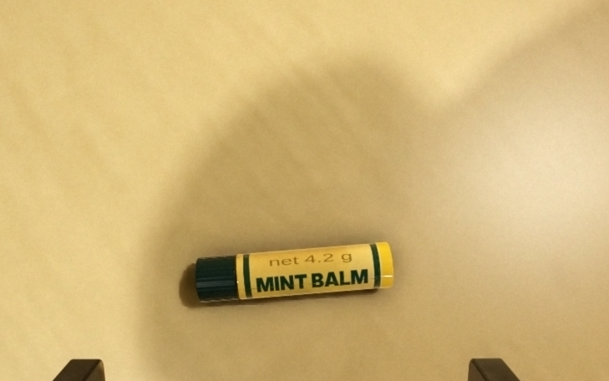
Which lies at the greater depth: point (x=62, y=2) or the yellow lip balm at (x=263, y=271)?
point (x=62, y=2)

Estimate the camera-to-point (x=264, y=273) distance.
17.7 cm

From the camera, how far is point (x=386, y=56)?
21.1 cm

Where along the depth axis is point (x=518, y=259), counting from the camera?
19.7 cm

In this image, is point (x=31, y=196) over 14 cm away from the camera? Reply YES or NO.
YES

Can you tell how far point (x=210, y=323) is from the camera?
18.9 cm

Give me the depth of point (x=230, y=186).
20.0 cm

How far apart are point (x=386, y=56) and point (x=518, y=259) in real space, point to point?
9.2 cm

